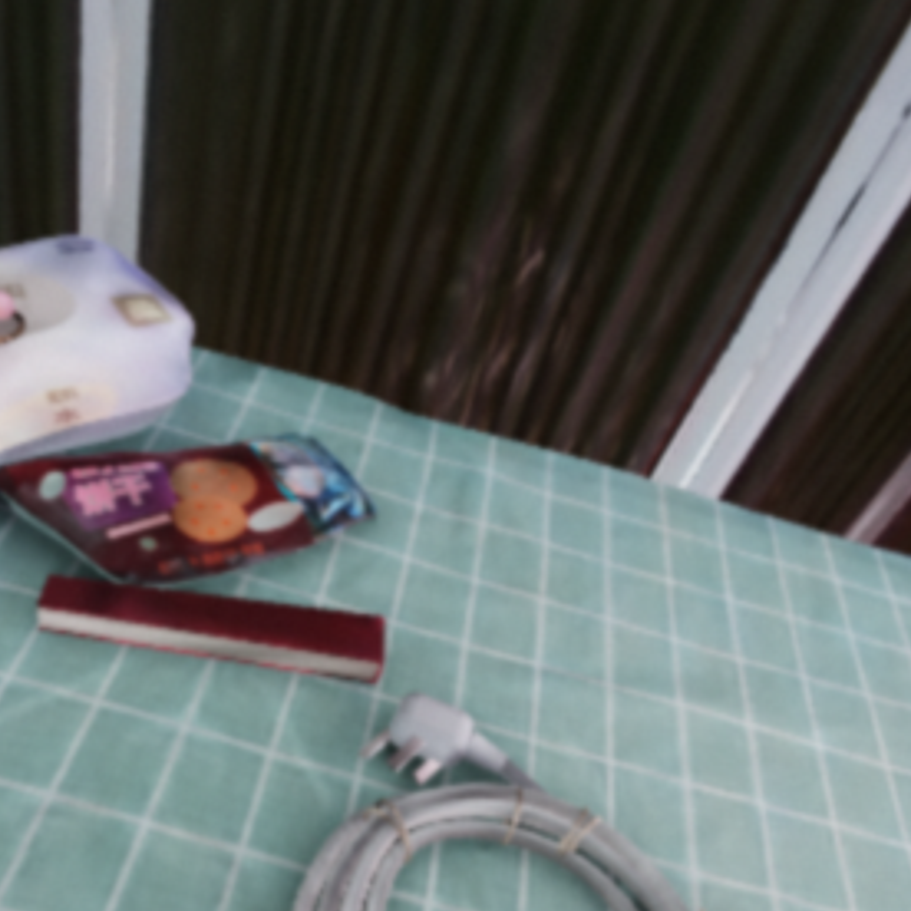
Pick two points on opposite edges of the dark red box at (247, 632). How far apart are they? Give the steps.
Actual size ≈ 15.7 cm
Endpoints: (36, 606), (385, 650)
Apparent size = √((385 − 36)² + (650 − 606)²) = 352 px
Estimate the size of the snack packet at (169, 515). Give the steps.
Actual size ≈ 17.2 cm
Endpoints: (43, 528), (369, 495)
Apparent size = √((369 − 43)² + (528 − 495)²) = 328 px
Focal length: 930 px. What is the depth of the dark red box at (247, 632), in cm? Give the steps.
Distance from the camera = focal length × actual size / apparent size = 930 × 15.7 / 352 = 41.5 cm
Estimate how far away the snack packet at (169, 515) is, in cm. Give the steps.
Distance from the camera = focal length × actual size / apparent size = 930 × 17.2 / 328 = 48.8 cm
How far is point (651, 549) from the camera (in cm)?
57.3
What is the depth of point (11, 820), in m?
0.357
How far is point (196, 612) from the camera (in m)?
0.428
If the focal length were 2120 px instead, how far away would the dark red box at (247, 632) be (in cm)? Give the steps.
Distance from the camera = focal length × actual size / apparent size = 2120 × 15.7 / 352 = 94.6 cm
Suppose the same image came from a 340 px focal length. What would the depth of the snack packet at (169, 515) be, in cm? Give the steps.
Distance from the camera = focal length × actual size / apparent size = 340 × 17.2 / 328 = 17.8 cm
